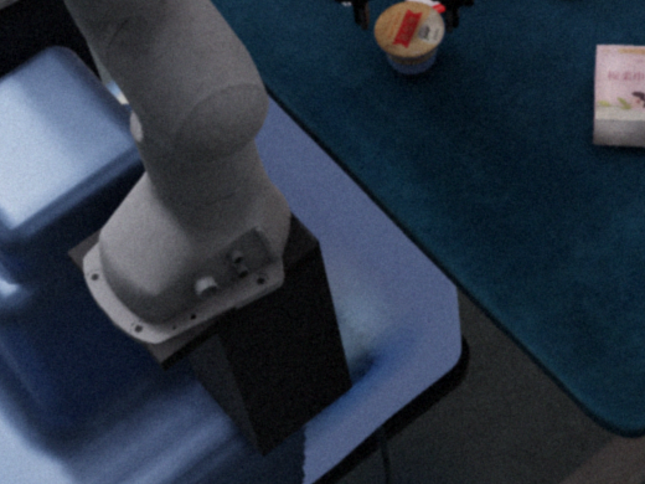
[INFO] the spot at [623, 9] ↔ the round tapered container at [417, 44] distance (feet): 0.8
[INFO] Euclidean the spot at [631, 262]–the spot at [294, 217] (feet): 1.2
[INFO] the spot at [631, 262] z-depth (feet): 5.7
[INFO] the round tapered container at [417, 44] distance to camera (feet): 6.1
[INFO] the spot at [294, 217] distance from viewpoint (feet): 6.0
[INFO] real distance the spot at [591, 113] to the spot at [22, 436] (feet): 2.7
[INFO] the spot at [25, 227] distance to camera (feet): 6.1
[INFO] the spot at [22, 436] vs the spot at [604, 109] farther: spot at [22, 436]
